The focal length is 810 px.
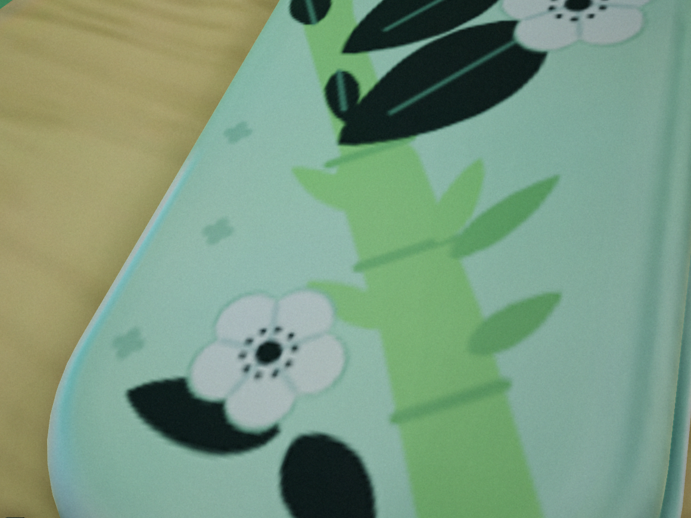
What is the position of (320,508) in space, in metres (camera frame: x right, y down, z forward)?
(-0.002, 0.024, 0.078)

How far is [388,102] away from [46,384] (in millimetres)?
76

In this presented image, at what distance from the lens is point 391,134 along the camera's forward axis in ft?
0.36

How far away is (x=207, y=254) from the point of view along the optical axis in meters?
0.10

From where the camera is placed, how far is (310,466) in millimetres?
81

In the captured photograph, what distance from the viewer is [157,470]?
0.09 meters

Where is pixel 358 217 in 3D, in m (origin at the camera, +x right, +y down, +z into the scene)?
(0.002, -0.005, 0.101)

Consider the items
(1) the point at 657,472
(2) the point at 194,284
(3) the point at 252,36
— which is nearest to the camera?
(1) the point at 657,472

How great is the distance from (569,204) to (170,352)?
0.05 m

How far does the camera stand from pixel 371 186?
0.340 feet

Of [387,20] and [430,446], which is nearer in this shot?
[430,446]

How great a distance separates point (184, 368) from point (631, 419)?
4.8cm

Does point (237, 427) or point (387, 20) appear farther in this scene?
point (387, 20)

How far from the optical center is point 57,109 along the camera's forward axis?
0.587 feet

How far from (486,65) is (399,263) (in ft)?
0.12

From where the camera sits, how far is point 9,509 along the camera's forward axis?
0.412ft

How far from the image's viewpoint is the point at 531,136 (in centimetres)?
10.2

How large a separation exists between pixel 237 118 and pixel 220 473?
0.182ft

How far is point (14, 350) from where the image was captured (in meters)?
0.14

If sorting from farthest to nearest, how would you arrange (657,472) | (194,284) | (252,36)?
(252,36) > (194,284) > (657,472)

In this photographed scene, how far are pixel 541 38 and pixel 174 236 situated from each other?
58 millimetres

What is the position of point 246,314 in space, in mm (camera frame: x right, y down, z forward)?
(-12, 7, 95)
